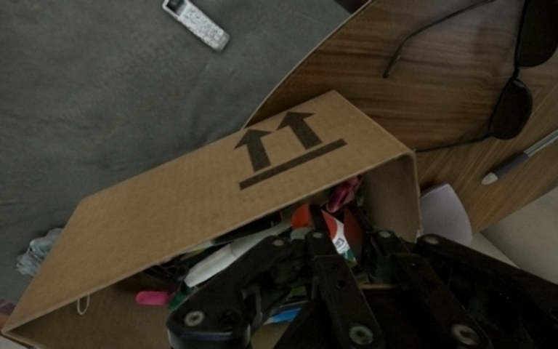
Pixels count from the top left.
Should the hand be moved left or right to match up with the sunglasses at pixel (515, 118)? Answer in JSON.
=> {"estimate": "right"}
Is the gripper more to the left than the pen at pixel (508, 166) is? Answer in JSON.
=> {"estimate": true}
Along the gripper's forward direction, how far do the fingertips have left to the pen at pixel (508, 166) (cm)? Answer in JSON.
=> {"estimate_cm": 16.2}
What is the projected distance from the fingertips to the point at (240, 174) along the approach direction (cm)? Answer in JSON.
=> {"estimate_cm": 0.7}
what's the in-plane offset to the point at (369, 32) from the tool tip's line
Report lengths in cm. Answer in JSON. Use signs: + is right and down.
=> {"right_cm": 3.7, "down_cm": -12.2}
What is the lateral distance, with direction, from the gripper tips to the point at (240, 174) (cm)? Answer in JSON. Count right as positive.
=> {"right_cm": -5.8}
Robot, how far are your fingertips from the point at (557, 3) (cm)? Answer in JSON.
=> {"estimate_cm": 23.3}
